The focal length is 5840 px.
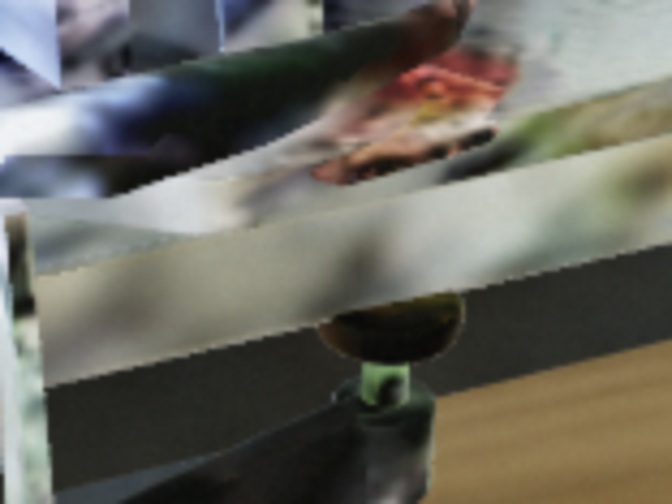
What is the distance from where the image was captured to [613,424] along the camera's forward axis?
2655 mm

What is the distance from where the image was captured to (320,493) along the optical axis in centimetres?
111.2

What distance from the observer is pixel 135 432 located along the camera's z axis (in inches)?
45.13

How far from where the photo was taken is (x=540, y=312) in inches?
46.21

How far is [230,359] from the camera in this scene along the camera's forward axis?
3.765ft

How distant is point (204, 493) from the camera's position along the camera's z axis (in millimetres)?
1097

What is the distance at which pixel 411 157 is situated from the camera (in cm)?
108.0

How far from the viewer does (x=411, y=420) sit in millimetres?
1112
